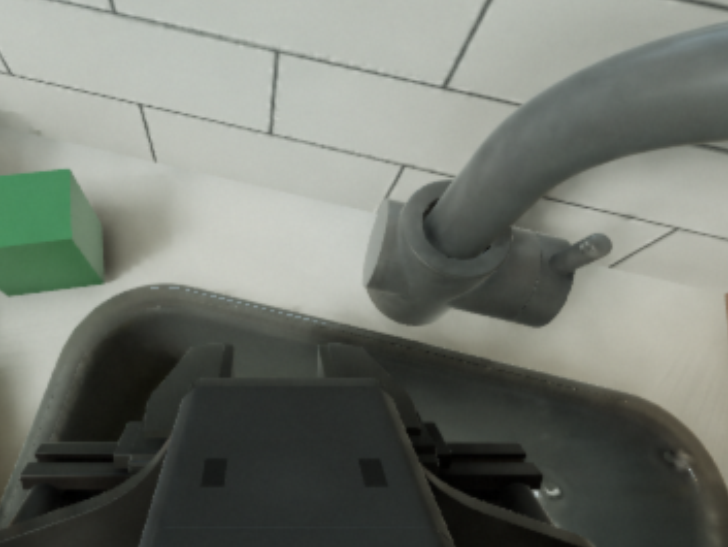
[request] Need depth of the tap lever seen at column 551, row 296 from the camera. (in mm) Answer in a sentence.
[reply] The scene depth at the tap lever seen at column 551, row 296 is 172mm.
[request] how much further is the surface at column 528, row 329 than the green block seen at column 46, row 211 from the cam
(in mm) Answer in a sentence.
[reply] The distance from the camera to the surface at column 528, row 329 exceeds that to the green block seen at column 46, row 211 by 68mm.
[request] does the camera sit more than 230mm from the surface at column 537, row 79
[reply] Nope.
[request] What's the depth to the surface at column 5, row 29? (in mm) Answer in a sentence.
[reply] In camera coordinates, the surface at column 5, row 29 has a depth of 143mm.
